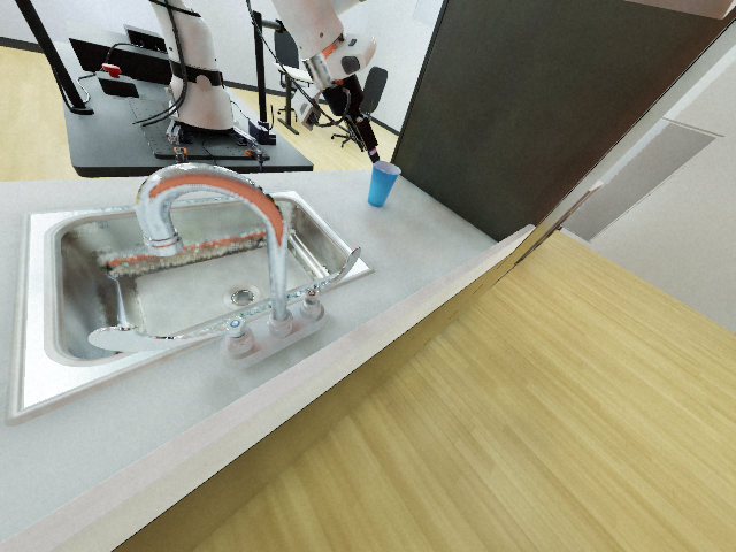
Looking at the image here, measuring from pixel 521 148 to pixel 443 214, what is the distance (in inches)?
11.00

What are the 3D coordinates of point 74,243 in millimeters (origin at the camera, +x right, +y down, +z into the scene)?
(-502, -56, 373)

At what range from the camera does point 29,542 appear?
0.377 ft

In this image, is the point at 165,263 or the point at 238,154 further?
the point at 238,154

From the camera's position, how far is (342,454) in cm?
93.1

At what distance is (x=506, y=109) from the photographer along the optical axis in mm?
638

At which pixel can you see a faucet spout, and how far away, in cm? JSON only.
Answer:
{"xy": [160, 238], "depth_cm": 16.9}

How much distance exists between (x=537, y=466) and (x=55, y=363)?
171.6 cm

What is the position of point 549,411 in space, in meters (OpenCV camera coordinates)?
(1.109, 0.827, 1.338)

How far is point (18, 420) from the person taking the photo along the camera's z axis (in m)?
0.206

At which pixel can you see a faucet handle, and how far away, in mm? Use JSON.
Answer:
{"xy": [142, 340], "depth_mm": 208}

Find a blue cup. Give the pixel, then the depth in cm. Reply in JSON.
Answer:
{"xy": [381, 191], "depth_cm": 65.7}

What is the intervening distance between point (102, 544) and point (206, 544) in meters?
0.908

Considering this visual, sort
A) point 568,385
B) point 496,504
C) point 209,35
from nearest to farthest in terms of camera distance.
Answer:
point 209,35 < point 496,504 < point 568,385

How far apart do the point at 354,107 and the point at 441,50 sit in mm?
549

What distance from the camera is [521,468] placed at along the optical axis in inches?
42.49

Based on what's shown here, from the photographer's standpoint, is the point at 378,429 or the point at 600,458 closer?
the point at 378,429

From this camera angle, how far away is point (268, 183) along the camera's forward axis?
62.5 centimetres

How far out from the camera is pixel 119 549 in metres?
0.184

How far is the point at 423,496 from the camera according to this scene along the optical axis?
35.82 inches
